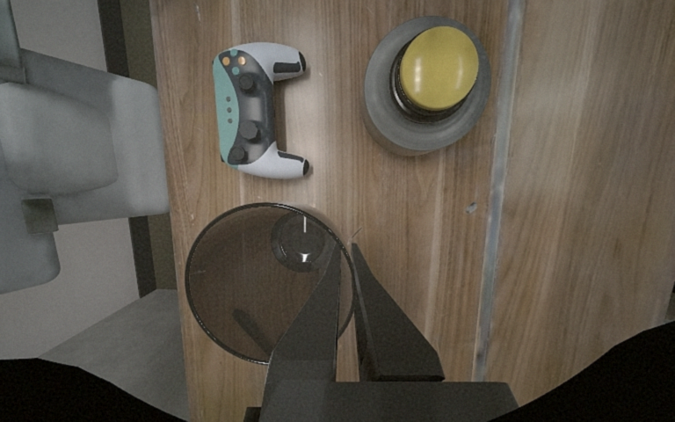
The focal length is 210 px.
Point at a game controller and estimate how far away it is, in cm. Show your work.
Location: (245, 100)
Edge pixels: (258, 42), (262, 176)
Size in pixels = √((262 − 258)² + (176 − 42)²) = 134 px
True size ≈ 14.8 cm
Depth = focal length × true size / size in pixels = 210 × 14.8 / 134 = 23.2 cm
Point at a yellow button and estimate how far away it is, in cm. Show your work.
Location: (428, 75)
Edge pixels: (404, 45), (463, 104)
Size in pixels = √((463 − 404)² + (104 − 45)²) = 83 px
True size ≈ 8.1 cm
Depth = focal length × true size / size in pixels = 210 × 8.1 / 83 = 20.5 cm
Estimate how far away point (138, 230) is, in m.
1.169
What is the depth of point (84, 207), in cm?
41.8
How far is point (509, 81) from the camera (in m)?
0.271
